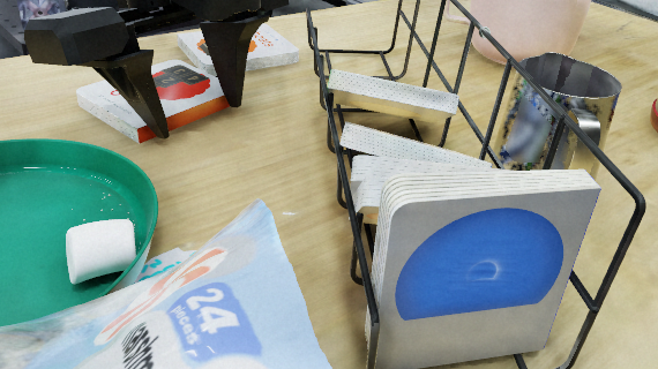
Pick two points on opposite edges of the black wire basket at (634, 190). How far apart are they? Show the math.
Real span: about 13.2 cm
Edges: (337, 190), (597, 147)
Span in pixels = sqrt((597 - 337)^2 + (190 - 147)^2) = 264 px
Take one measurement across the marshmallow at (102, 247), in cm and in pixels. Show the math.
Real span: about 3.4 cm
Edges: (67, 257), (134, 240)
Span in pixels = sqrt((134 - 67)^2 + (257 - 240)^2) = 69 px
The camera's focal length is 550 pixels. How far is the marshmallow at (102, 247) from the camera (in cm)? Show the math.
Depth = focal length * real span / span in pixels = 550 * 3.4 / 69 = 27.1 cm
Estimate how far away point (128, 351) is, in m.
0.158
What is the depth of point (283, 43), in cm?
57.2
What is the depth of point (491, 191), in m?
0.214
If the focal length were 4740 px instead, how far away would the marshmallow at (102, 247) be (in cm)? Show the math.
Depth = focal length * real span / span in pixels = 4740 * 3.4 / 69 = 233.6 cm
